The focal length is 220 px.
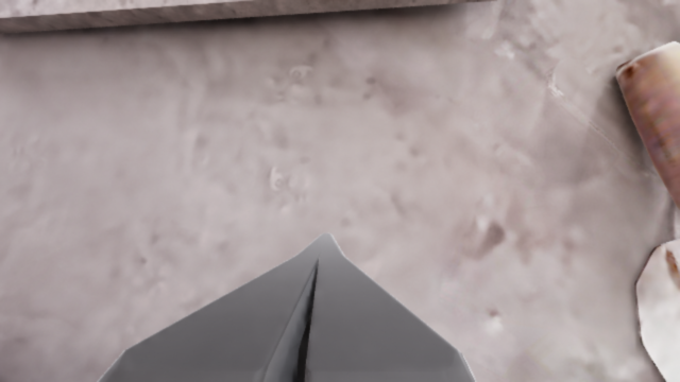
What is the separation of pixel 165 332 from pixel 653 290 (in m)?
0.339

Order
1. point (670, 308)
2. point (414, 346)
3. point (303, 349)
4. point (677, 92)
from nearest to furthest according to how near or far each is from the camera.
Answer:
point (414, 346) → point (303, 349) → point (677, 92) → point (670, 308)

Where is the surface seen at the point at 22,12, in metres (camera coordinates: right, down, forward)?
(-0.248, -0.140, 0.169)

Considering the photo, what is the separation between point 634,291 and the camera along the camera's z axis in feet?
0.613

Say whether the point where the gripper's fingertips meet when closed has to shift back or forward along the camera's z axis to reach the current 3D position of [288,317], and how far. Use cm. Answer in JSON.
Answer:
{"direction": "back", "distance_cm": 6.7}

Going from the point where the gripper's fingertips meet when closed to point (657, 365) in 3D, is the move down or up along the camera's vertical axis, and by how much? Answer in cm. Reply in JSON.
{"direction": "down", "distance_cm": 12.7}

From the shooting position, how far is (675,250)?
0.184 meters

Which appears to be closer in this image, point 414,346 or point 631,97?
point 414,346

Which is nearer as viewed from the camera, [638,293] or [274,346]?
[274,346]

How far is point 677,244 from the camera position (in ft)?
0.604

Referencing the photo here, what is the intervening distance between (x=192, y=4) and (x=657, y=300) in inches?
17.72

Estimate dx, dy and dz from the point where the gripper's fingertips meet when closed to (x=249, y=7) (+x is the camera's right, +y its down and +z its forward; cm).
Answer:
(-6.4, -16.6, 6.6)

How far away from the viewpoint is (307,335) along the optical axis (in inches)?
2.80

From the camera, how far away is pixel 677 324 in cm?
18.6

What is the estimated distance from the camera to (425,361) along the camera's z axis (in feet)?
0.081

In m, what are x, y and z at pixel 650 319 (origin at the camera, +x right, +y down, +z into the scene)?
(0.268, 0.111, 0.186)

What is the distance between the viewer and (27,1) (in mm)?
168

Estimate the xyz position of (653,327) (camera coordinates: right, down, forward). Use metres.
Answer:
(0.271, 0.118, 0.186)

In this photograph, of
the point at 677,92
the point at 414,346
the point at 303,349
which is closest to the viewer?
the point at 414,346

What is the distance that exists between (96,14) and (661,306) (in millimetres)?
524

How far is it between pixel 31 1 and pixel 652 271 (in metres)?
0.553

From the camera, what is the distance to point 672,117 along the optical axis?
15.5 cm

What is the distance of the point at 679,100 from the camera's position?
5.98 inches

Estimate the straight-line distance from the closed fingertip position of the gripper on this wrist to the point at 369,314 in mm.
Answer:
68

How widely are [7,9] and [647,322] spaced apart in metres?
0.585

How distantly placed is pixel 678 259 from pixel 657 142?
108 millimetres

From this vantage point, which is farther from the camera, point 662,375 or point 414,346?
point 662,375
